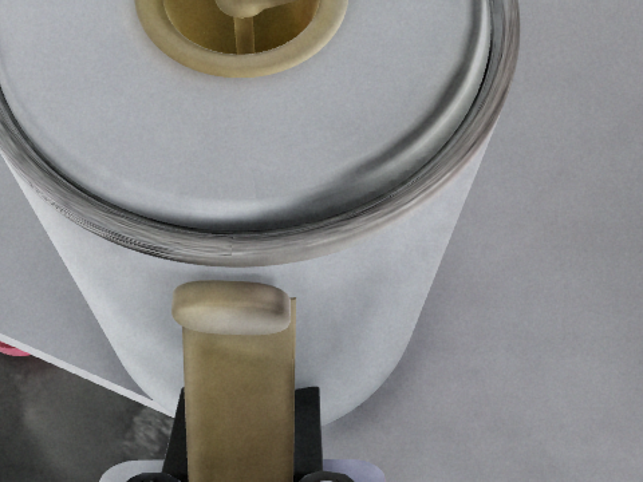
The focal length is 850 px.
**Could you estimate how far the white lidded container at pixel (326, 279) is from the camera?
A: 0.21 meters
B: 0.09 meters
C: 0.14 meters**
C

**Of the two, the point at (194, 241) and the point at (535, 3), which is closest to the camera?
A: the point at (194, 241)
B: the point at (535, 3)**
A

**Of the point at (378, 400) and the point at (298, 228), which sits deeper in the scene?
A: the point at (298, 228)
B: the point at (378, 400)**
B

**Would you say the point at (304, 458) sits under 0.37 meters away from the camera?
A: Yes
B: No**
A

**If I'm looking through this camera, how far away is the point at (440, 284)?
A: 0.25 meters
B: 0.06 meters
C: 0.12 meters**
A

**Camera distance of the point at (441, 359)?
A: 0.51 meters
B: 0.25 meters
C: 1.04 meters
D: 2.15 meters**
B

